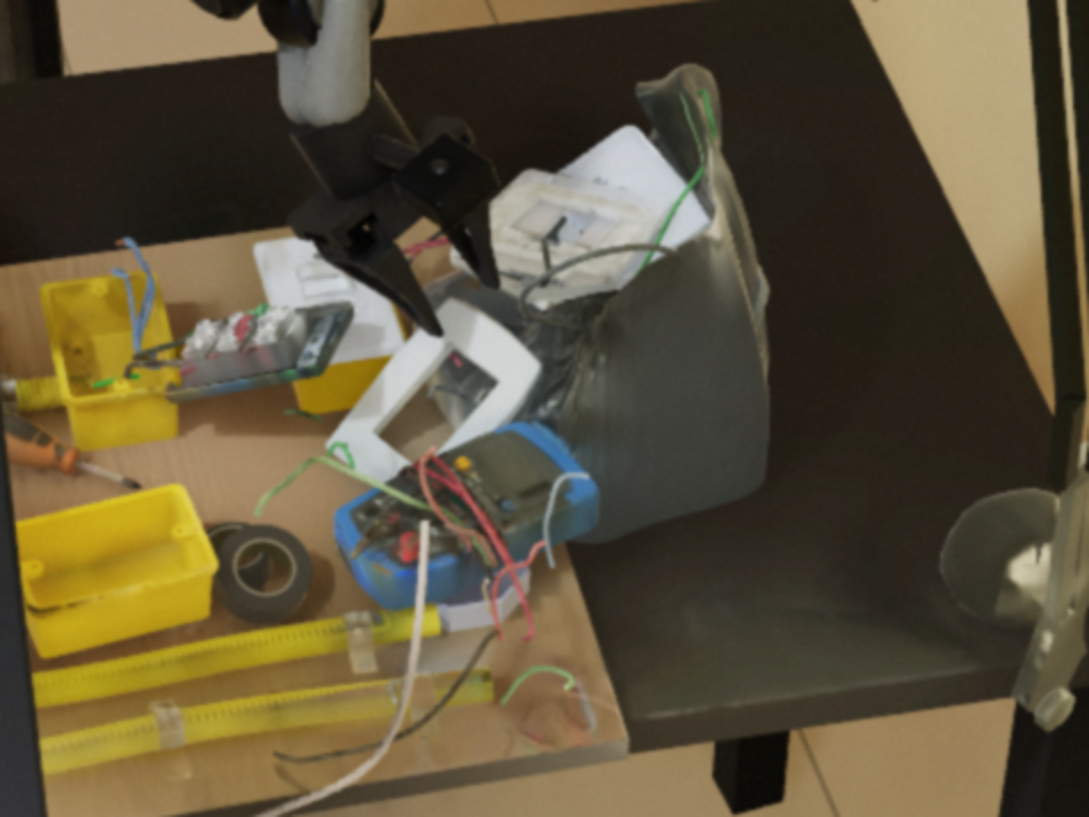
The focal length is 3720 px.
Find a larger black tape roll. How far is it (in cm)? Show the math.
Pixel: (240, 594)
Endpoints: (246, 620), (277, 527)
Size in the image = √((277 − 246)² + (620 − 527)²) = 98 px
Physical size ≈ 5.6 cm
Depth = focal length × physical size / size in the image = 3720 × 5.6 / 98 = 212.6 cm
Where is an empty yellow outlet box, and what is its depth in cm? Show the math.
Pixel: (160, 557)
Endpoints: (99, 502), (133, 636)
Size in the image = √((133 − 99)² + (636 − 502)²) = 138 px
Physical size ≈ 7.7 cm
Depth = focal length × physical size / size in the image = 3720 × 7.7 / 138 = 207.6 cm
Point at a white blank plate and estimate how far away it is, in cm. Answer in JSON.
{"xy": [640, 158], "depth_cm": 226.4}
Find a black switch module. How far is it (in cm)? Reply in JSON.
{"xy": [261, 345], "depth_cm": 210.5}
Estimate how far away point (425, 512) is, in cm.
206.4
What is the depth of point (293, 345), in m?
2.113
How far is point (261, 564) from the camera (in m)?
2.081
